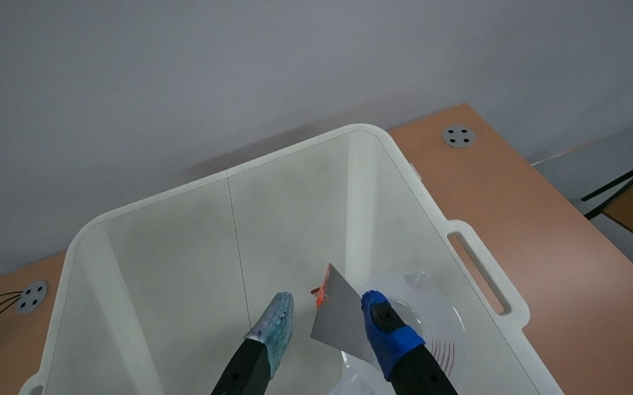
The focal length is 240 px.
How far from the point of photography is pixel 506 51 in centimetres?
60.0

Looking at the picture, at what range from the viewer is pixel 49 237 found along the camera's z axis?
62.1cm

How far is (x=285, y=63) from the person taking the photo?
448 millimetres

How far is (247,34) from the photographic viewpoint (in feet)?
1.28

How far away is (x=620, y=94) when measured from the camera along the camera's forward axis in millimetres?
991

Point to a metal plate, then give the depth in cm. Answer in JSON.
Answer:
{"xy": [333, 318], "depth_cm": 15.7}

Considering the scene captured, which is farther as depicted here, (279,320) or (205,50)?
(205,50)

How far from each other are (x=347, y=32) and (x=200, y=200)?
1.294ft

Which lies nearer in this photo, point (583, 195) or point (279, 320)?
point (279, 320)

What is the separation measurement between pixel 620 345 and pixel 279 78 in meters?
0.74

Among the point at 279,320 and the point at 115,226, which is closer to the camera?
the point at 279,320

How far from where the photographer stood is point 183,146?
20.72 inches

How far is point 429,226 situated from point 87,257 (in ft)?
1.62

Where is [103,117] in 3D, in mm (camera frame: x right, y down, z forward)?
(-378, -142, 424)

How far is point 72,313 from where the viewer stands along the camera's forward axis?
0.32m

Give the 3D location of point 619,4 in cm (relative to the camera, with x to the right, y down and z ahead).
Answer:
(74.9, -47.9, 59.1)

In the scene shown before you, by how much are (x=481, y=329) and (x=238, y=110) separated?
0.52 m

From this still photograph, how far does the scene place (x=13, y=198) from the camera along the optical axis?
49.8 centimetres
